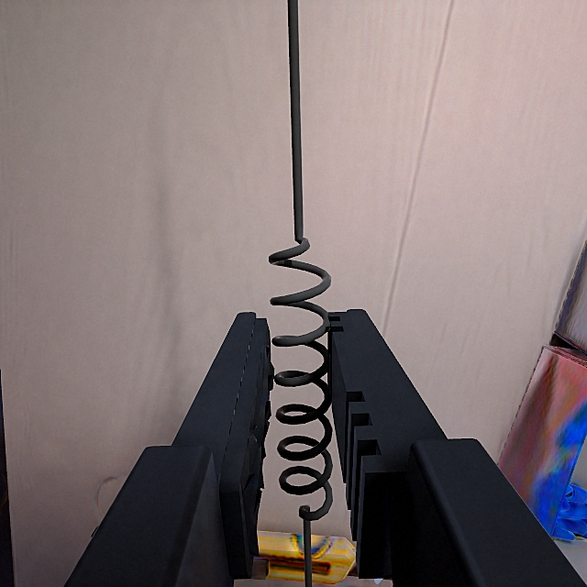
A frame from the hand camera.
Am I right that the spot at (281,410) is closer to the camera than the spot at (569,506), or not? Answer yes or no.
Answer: Yes.
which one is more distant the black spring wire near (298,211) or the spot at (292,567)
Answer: The spot at (292,567).
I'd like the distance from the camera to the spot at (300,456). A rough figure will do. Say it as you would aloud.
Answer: Seven centimetres.
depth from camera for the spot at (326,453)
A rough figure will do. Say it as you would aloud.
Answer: Seven centimetres.
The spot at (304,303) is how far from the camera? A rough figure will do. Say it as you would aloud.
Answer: Seven centimetres.
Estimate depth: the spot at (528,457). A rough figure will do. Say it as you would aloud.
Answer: Seventeen centimetres.
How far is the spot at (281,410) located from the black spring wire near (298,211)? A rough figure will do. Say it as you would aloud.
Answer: Four centimetres.
